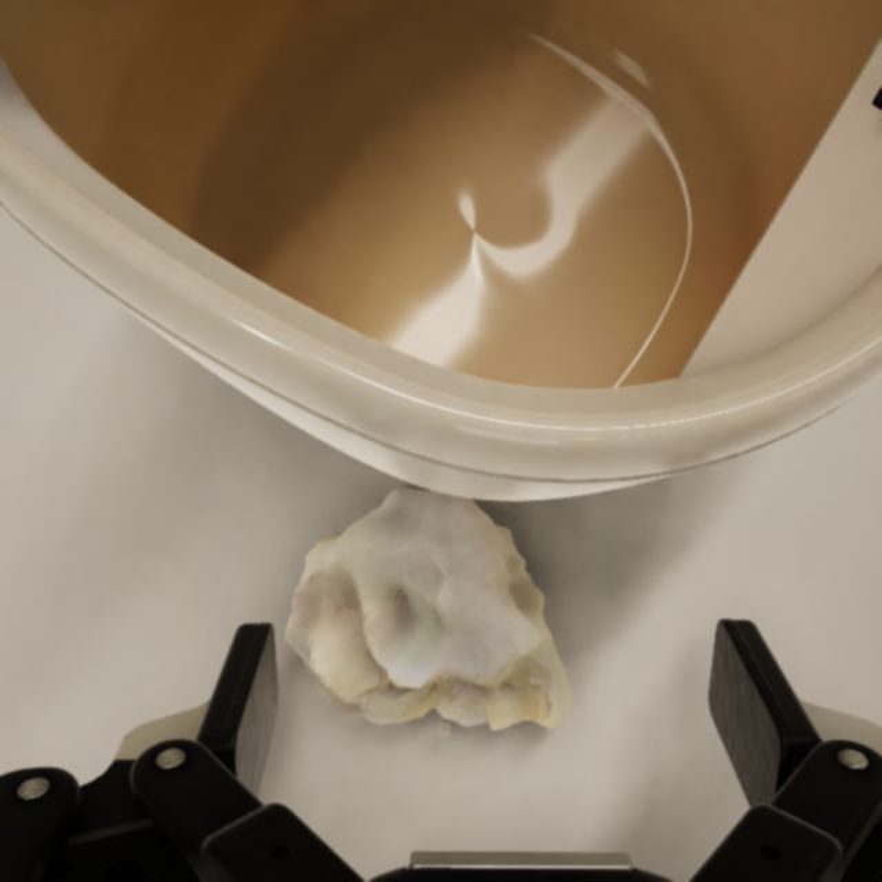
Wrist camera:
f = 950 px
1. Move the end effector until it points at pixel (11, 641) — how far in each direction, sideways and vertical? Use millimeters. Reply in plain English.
Slide 113 mm left and 17 mm down.
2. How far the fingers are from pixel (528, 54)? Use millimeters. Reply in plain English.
roughly 143 mm
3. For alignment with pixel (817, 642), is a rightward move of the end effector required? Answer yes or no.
yes
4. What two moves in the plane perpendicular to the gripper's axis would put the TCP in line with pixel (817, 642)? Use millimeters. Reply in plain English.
Move the gripper 80 mm right and 18 mm down.
